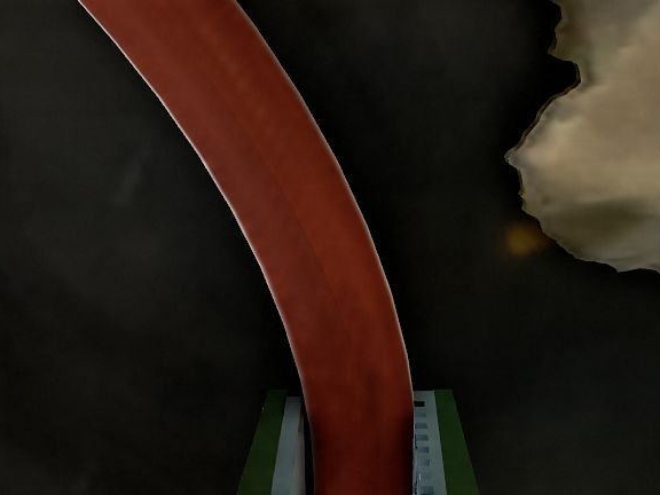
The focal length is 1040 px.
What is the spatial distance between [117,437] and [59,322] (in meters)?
0.029

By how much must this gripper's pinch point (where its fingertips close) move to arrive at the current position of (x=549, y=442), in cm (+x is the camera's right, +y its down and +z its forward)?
(4.2, 0.4, 2.5)

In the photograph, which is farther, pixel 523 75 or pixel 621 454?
pixel 621 454

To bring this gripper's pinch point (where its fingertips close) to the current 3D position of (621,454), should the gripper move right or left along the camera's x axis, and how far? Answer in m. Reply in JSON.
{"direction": "right", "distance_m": 0.057}

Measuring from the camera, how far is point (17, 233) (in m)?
0.210

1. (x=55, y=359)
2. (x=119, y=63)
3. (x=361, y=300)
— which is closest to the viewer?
(x=361, y=300)

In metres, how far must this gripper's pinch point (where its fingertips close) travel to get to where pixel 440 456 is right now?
0.029

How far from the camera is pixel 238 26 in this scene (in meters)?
0.164

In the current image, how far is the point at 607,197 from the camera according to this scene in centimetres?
18.7

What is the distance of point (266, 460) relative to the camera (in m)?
0.171

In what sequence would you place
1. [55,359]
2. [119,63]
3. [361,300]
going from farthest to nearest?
1. [55,359]
2. [119,63]
3. [361,300]

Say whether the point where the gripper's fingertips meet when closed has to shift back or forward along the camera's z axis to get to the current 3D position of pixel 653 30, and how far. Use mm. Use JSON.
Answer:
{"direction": "back", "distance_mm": 23}

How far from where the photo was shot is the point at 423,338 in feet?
0.704

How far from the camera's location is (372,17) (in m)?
0.193

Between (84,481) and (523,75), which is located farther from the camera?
(84,481)

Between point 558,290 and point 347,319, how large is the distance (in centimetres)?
5.5

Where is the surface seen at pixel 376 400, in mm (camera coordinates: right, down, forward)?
(8, 27, 183)

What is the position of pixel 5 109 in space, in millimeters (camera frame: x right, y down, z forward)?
(-62, -27, 202)

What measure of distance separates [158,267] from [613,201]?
0.298 feet

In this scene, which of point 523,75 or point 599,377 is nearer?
point 523,75

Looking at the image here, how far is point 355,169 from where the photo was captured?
203 millimetres

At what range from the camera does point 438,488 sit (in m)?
0.162

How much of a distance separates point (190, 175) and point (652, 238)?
90 millimetres

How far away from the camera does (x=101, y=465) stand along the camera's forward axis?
22.7cm

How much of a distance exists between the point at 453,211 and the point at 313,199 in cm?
4.4

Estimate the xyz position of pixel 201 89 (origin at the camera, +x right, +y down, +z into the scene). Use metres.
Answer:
(-0.020, -0.025, 0.165)

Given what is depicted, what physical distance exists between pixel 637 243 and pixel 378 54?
60 millimetres
